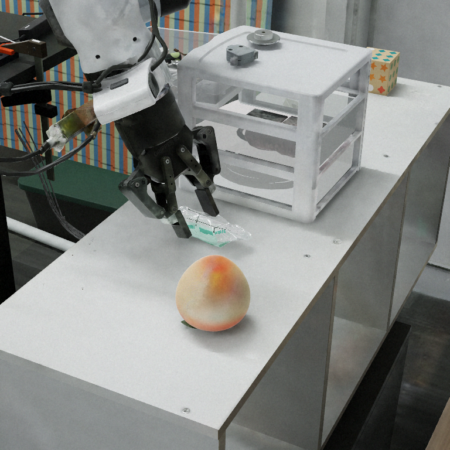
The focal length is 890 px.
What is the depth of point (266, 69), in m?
1.095
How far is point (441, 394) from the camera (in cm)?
201.3
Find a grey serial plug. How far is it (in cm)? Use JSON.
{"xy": [242, 56], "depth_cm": 109.4}
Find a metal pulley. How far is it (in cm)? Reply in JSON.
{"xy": [258, 39], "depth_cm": 115.8}
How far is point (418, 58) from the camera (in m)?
2.207
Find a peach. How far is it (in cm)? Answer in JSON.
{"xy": [214, 296], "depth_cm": 88.1}
